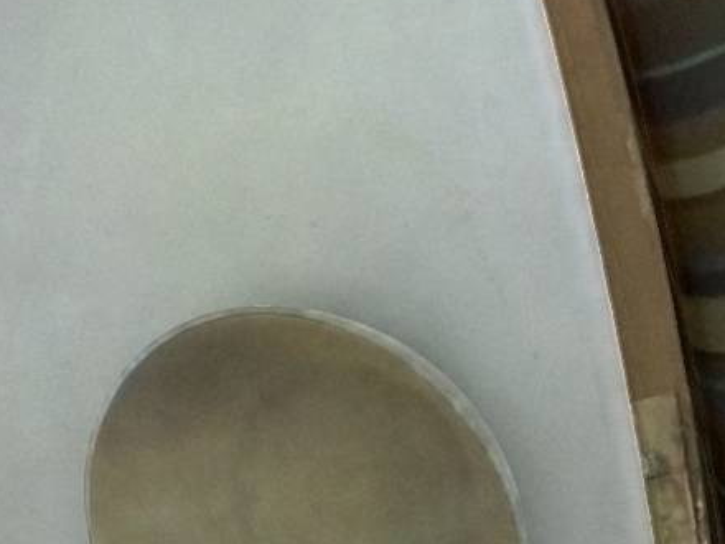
Give me the range from the camera to the surface at (228, 488). (in cm) Tell me briefly.
27.0 centimetres, roughly.

How much is the distance from the surface at (656, 493) to the surface at (475, 454) (cm)? Answer in a sentence.
They're about 9.6 centimetres apart.

What distance separates the surface at (280, 419) from the camera (cm)? Tell me briefly.
Roughly 27.0 centimetres from the viewpoint.

Estimate the distance that separates the surface at (208, 434) and the surface at (203, 404). (in cm) Tell me briefly.
Just about 1.5 centimetres.

At what distance from the camera does the surface at (475, 454) appear (cm)? Answer in a sentence.
I'd estimate 22.9 centimetres.

